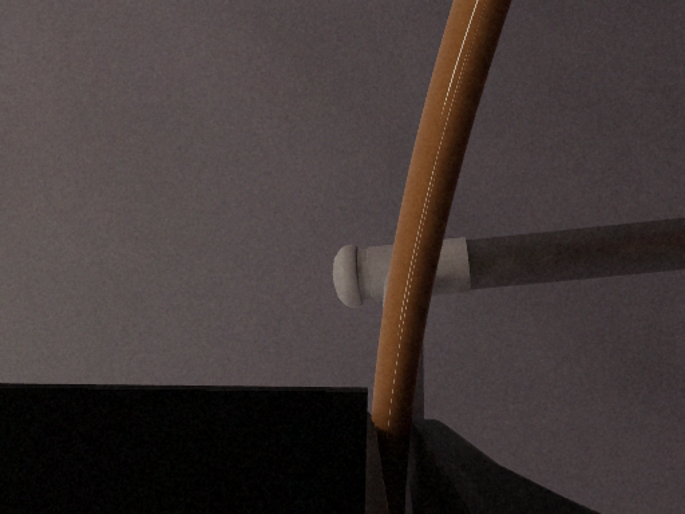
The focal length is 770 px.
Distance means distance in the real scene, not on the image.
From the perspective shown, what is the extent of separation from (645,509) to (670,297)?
14.7cm

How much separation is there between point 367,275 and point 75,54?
474 mm

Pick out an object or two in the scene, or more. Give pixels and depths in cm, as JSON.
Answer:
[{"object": "orange hanger", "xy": [480, 38], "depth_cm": 9.2}]

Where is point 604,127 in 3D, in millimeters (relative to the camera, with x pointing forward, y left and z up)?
(587, -200, 99)

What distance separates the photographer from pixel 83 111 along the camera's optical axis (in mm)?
675

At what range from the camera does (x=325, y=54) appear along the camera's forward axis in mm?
647

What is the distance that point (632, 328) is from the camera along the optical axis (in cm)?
54.5

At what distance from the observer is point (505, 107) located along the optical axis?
1.986 feet

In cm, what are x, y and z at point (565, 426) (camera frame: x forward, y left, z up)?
(53.6, -15.6, -11.8)

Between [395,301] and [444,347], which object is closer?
[395,301]

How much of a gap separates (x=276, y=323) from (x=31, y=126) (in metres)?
0.29

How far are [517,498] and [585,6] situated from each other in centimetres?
60.6

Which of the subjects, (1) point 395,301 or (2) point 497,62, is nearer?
(1) point 395,301

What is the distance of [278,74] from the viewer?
65.0cm

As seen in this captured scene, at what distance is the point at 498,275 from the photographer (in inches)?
13.19

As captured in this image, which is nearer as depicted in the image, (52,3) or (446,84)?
(446,84)

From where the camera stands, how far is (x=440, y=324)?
1.870 ft

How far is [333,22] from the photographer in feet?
2.14
